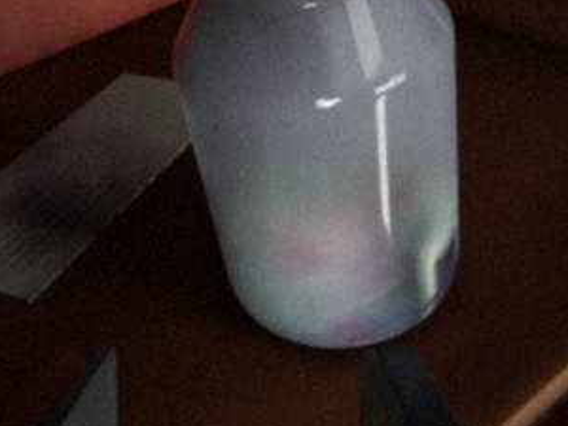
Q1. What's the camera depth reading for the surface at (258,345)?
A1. The z-distance from the camera to the surface at (258,345) is 262 mm.

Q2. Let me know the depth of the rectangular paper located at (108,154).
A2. Judging by eye, the rectangular paper located at (108,154) is 367 mm from the camera.

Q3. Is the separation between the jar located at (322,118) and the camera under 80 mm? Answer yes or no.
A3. No

